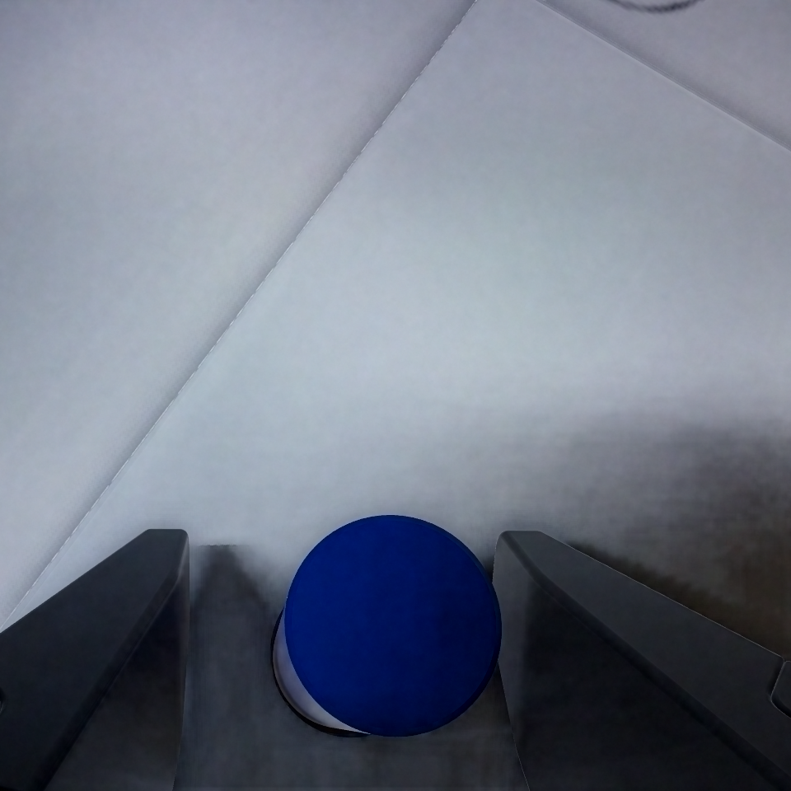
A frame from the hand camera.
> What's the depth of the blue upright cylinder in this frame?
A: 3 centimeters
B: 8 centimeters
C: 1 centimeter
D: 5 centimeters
B
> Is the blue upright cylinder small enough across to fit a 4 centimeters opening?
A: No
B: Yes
B
